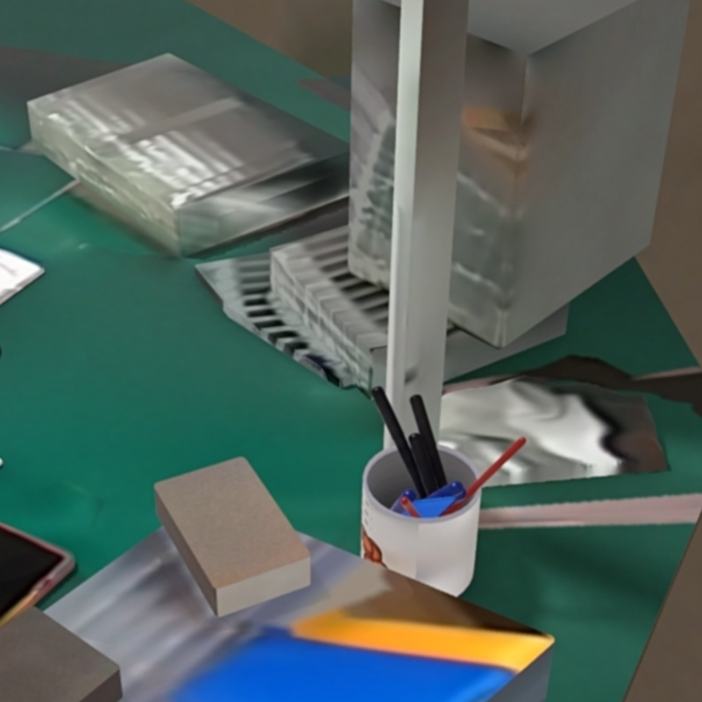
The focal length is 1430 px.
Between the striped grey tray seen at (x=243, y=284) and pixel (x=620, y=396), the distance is 34 cm.
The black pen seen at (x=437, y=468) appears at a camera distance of 96 cm.
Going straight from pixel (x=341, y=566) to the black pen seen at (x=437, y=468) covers 13 cm.
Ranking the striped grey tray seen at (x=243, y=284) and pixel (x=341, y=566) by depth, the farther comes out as the striped grey tray seen at (x=243, y=284).
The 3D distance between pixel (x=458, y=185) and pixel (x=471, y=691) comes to 41 cm.
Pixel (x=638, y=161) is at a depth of 115 cm.
